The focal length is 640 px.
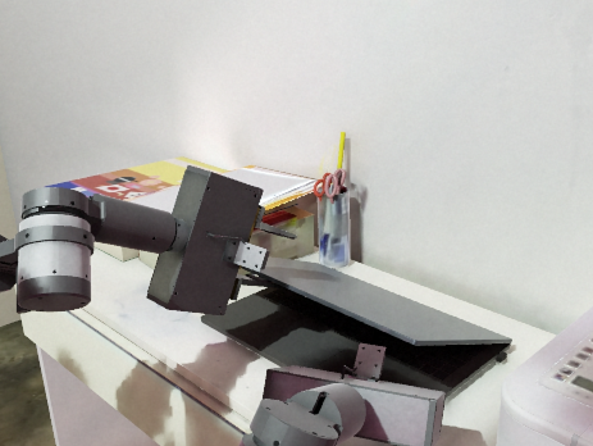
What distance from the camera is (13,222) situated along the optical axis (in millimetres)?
2385

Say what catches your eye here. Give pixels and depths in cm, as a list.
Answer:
- clear pen holder (331,226): 106.7 cm

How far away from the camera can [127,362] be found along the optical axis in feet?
2.980

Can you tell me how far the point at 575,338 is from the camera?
1.900 feet

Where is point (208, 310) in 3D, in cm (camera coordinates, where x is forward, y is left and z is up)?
(73.7, 10.1, -10.1)

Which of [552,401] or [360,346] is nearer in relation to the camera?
[552,401]

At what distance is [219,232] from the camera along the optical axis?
722 millimetres

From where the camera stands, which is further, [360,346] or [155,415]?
[155,415]

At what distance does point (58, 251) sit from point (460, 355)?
499 millimetres

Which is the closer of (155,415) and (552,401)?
(552,401)

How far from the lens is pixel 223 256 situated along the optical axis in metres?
0.731

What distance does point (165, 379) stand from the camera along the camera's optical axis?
0.836 meters

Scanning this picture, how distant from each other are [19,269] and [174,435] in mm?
390

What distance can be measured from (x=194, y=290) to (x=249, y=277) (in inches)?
4.12

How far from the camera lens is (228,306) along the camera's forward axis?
94.5cm

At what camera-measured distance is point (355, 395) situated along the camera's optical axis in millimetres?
519

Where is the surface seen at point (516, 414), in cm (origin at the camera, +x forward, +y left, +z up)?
(48.6, -17.2, -14.9)

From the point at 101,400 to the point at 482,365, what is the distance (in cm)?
88.9
